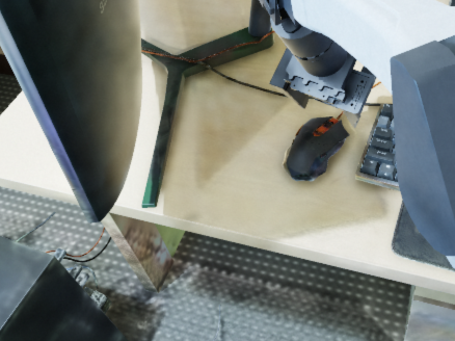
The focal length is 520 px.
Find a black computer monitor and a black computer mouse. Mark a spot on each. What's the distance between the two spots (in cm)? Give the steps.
Black computer monitor: pixel (45, 17), depth ≈ 40.7 cm
Black computer mouse: pixel (331, 136), depth ≈ 75.7 cm
Offset across the image ≈ 27.8 cm
Depth offset = 75.7 - 40.7 = 35.0 cm
Total distance = √(offset across the image² + depth offset²) = √(27.8² + 35.0²) = 44.7 cm
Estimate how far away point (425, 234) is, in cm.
32.9
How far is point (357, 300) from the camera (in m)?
1.403
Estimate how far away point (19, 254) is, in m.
1.049
